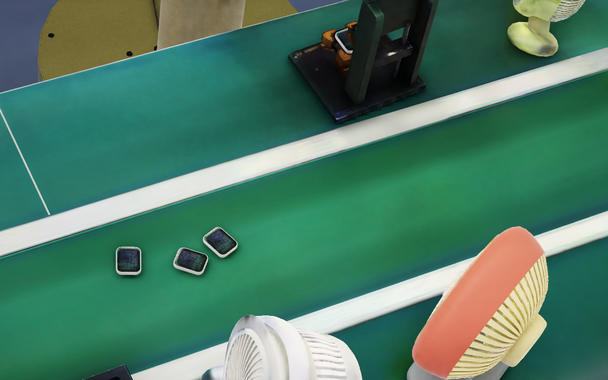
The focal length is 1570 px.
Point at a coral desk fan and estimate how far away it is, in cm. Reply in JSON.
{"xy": [478, 329], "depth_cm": 212.2}
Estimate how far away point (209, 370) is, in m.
2.23
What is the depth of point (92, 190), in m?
2.44
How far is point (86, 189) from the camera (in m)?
2.44
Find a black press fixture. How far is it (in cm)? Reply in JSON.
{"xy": [337, 83], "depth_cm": 261.8}
